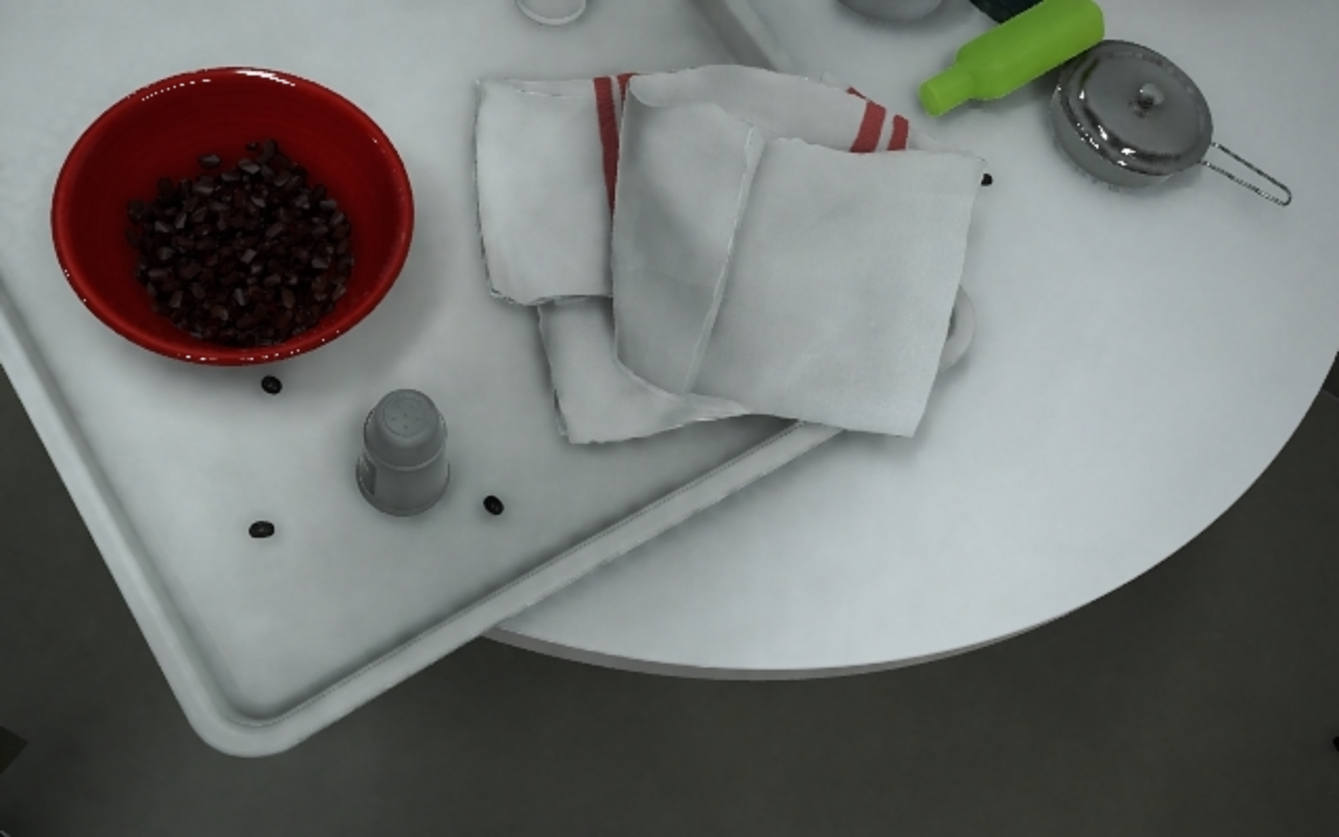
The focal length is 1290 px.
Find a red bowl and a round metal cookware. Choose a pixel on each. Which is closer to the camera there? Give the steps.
Red bowl: at (168, 118), depth ~ 63.3 cm
Round metal cookware: at (1124, 80), depth ~ 79.3 cm
Compare the depths: 63.3 < 79.3
Closer to the camera: red bowl
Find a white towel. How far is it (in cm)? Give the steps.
Position in the image: (848, 306)
Opposite edges: (615, 211), (962, 273)
Size in pixels = sqrt((962 - 615)**2 + (273 - 211)**2) = 352 px
Physical size ~ 18.4 cm
Depth = focal length * physical size / size in pixels = 1290 * 18.4 / 352 = 67.4 cm
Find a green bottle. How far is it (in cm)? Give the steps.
Position in the image: (976, 63)
Opposite edges: (922, 103), (1100, 6)
Size in pixels = sqrt((1100 - 922)**2 + (103 - 6)**2) = 203 px
Physical size ~ 12.3 cm
Depth = focal length * physical size / size in pixels = 1290 * 12.3 / 203 = 78.2 cm
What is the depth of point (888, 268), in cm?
66.5
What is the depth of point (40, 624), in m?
1.257
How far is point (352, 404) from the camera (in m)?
0.639
